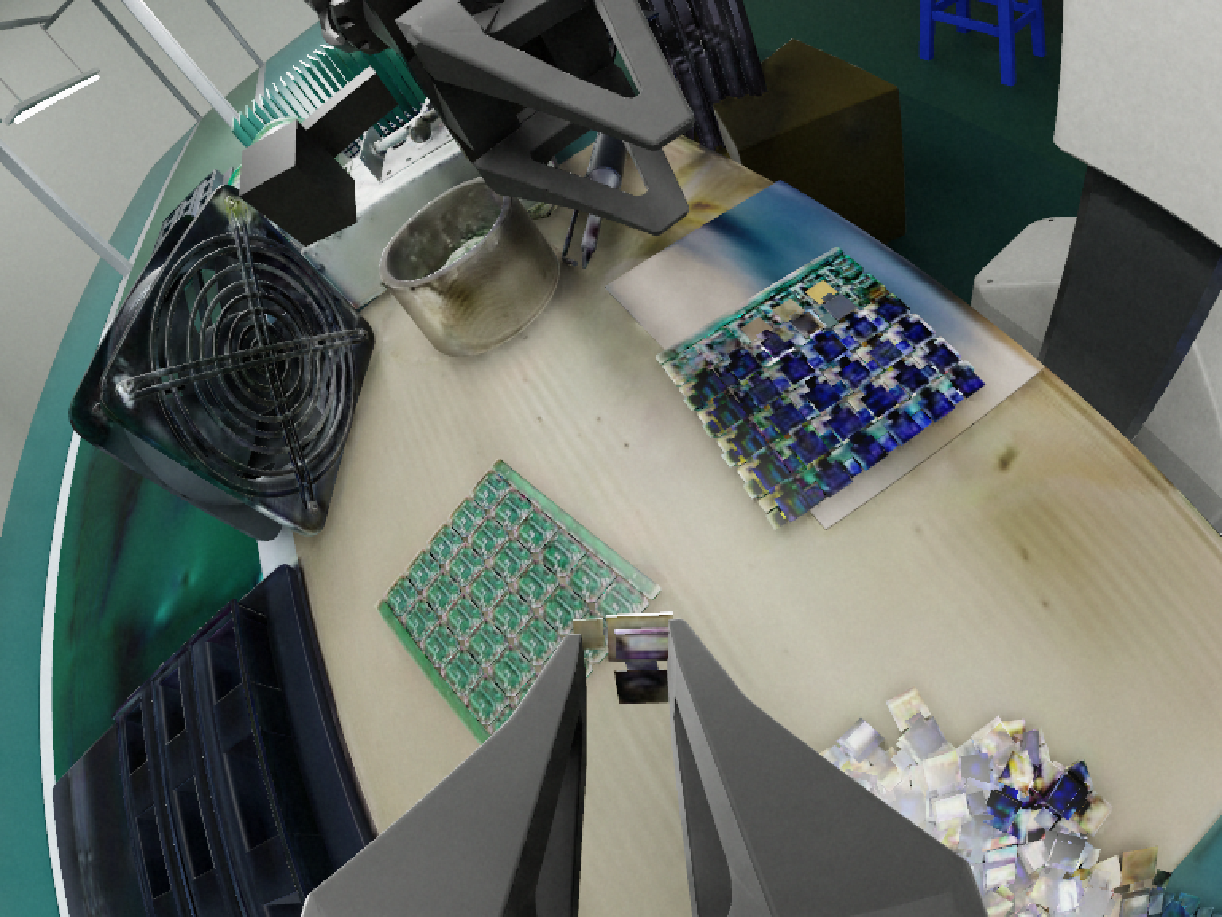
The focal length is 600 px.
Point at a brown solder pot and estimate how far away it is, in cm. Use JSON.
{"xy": [494, 311], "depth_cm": 32.4}
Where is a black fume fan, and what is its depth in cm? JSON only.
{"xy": [217, 430], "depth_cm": 28.3}
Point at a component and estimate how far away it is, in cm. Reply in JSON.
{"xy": [627, 647], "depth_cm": 11.0}
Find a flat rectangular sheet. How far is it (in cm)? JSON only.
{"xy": [748, 253], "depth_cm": 30.6}
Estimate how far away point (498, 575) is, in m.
0.267
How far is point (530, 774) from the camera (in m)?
0.064
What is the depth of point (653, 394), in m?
0.287
